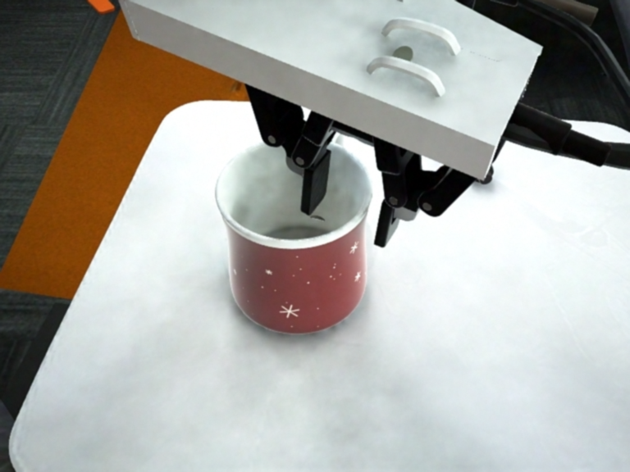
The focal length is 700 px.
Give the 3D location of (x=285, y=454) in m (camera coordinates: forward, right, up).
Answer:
(0.386, -0.016, -0.121)

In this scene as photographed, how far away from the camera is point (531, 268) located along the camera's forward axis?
47.6cm

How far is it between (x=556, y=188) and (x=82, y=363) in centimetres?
36.2

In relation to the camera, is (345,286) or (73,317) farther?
(73,317)

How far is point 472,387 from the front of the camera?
413 mm

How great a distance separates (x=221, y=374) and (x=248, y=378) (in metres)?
0.017

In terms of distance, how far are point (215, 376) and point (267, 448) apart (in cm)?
5.8

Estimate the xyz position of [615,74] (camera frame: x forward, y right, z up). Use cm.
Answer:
(24.0, 10.4, 5.6)

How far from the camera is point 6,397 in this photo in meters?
1.019

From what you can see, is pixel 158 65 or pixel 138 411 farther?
pixel 158 65

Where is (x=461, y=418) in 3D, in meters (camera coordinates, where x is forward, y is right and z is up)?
(0.399, 0.084, -0.105)

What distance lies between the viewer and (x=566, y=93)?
1694 mm

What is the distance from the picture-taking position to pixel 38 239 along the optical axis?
1.382 meters

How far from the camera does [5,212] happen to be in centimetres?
143.7

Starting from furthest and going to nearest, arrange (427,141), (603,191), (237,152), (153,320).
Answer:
(237,152)
(603,191)
(153,320)
(427,141)

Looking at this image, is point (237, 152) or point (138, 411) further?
point (237, 152)

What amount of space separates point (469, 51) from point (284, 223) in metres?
0.287

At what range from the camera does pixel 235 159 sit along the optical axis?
16.64 inches

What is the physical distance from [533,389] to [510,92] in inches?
10.09

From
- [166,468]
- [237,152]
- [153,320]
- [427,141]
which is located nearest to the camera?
[427,141]

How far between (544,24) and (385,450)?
1.785 m

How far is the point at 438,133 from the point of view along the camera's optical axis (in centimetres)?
20.7

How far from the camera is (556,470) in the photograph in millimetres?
377
